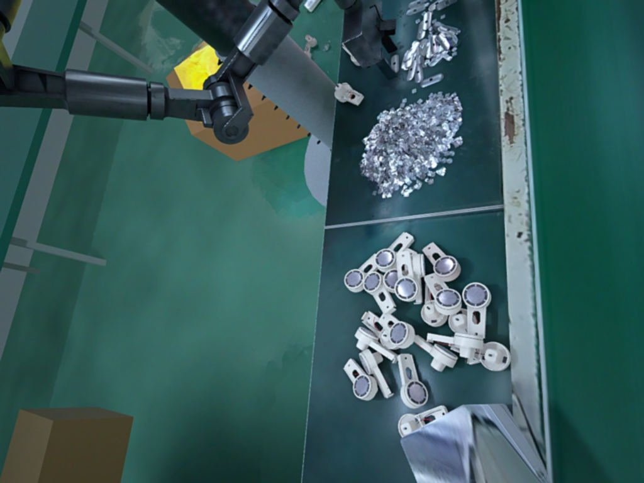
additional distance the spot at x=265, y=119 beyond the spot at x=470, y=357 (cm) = 127.8
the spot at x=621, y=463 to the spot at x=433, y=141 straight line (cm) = 60.6
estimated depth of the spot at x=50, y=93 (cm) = 66.1
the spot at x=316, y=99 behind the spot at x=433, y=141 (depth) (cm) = 30.8
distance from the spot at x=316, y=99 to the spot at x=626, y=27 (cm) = 70.0
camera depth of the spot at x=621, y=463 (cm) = 54.6
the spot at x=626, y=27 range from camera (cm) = 69.9
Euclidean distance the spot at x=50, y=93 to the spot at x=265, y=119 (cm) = 131.1
